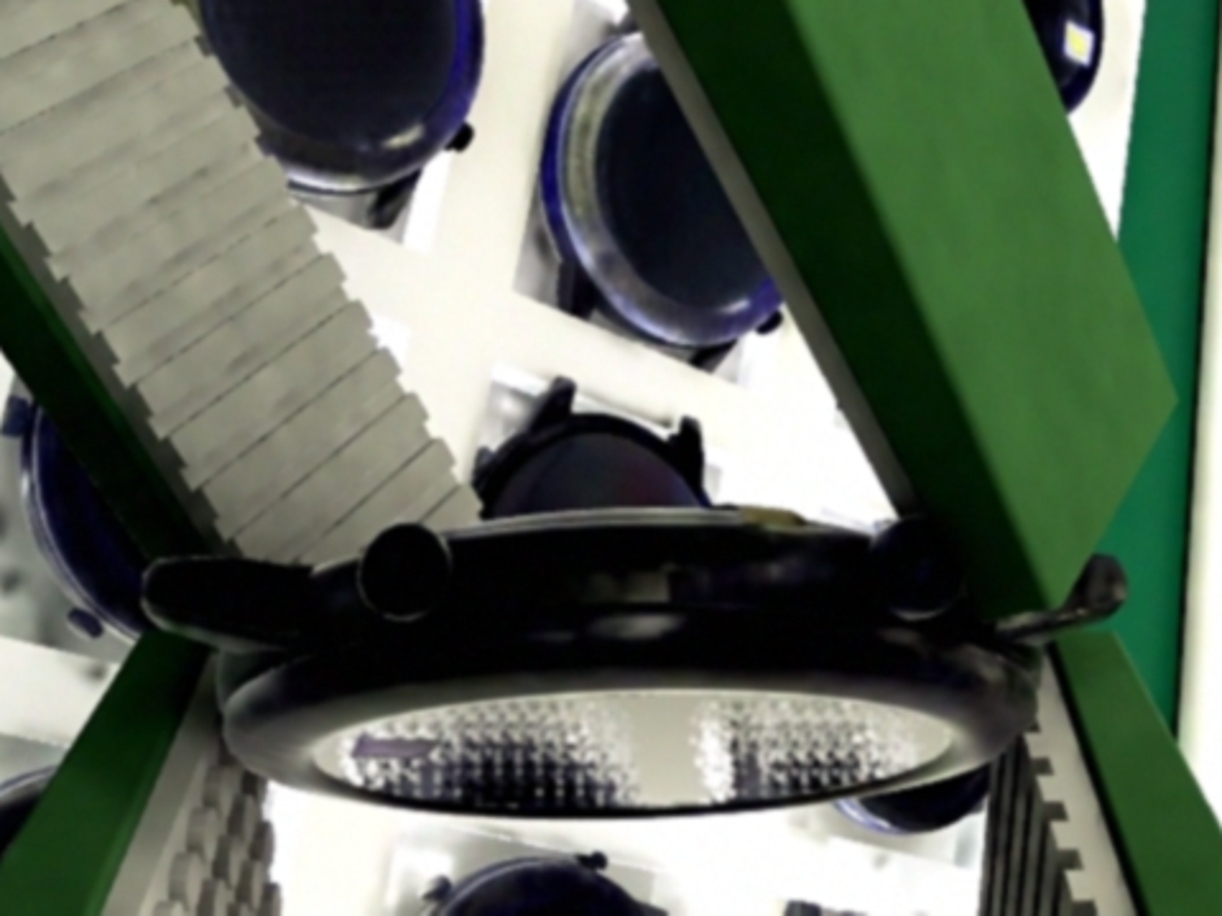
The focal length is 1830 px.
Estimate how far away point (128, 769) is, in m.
0.105
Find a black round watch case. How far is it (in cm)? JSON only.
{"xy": [524, 657], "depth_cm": 9.2}
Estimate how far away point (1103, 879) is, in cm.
9.7
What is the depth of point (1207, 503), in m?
0.449
